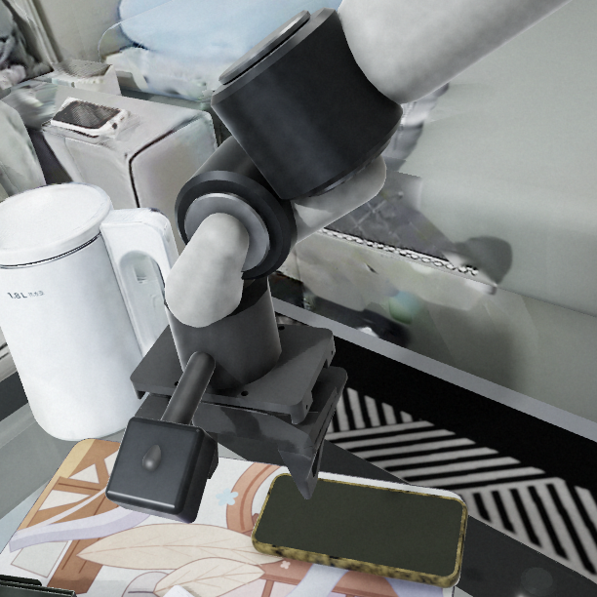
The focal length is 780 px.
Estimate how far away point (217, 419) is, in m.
0.424
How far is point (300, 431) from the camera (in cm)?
40.3
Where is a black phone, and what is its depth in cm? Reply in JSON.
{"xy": [379, 531], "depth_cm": 61.1}
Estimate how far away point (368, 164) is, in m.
0.319
